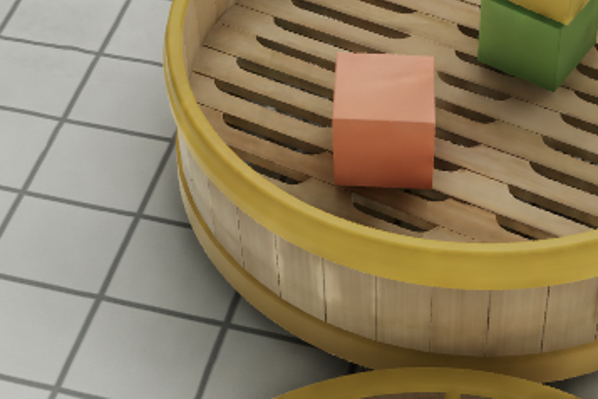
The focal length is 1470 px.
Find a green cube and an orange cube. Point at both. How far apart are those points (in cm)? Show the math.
Green cube: at (516, 39), depth: about 54.8 cm
Orange cube: at (367, 106), depth: about 50.4 cm
Difference across the image: about 6.2 cm
Depth difference = 54.8 - 50.4 = 4.4 cm
Straight-line distance = sqrt(difference across the image^2 + depth difference^2) = sqrt(6.2^2 + 4.4^2) = 7.6 cm
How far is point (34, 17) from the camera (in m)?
0.636
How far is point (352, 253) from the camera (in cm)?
46.0
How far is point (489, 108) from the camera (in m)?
0.549
